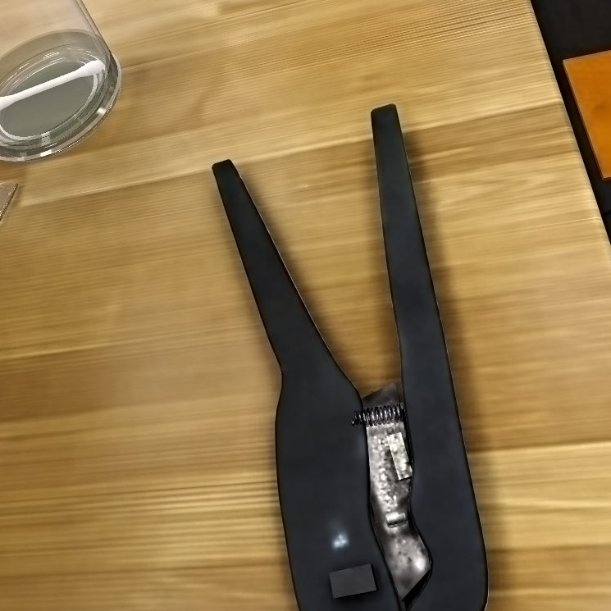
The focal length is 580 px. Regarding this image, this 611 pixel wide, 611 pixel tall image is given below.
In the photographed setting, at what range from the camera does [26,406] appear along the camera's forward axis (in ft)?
0.716

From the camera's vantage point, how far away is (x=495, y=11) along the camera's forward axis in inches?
10.30

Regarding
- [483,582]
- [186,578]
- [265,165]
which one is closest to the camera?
[483,582]

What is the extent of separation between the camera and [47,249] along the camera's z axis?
0.256 meters

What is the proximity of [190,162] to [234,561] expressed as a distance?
170 millimetres

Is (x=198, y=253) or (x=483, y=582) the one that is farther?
(x=198, y=253)

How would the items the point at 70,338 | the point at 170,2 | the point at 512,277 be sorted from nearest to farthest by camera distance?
the point at 512,277 < the point at 70,338 < the point at 170,2

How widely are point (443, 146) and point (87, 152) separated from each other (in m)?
0.168

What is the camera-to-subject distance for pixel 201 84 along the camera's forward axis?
0.286 metres

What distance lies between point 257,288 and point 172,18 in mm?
196

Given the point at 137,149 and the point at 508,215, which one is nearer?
the point at 508,215

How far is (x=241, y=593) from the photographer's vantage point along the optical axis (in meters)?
0.168

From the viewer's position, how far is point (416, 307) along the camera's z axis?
18.1 cm

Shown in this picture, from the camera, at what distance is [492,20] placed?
0.260m

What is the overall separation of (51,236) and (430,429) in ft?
0.625

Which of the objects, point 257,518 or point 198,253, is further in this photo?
point 198,253

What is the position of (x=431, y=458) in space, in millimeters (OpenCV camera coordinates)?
(35, 42, 158)

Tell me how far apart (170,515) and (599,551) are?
5.00 inches

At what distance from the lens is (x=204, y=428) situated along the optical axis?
7.74 inches

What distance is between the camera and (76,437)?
0.678 feet

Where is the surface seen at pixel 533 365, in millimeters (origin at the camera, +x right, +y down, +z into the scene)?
(72, 19, 181)

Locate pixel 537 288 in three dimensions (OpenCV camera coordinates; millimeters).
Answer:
(78, -6, 193)

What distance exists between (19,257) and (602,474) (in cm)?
24.3
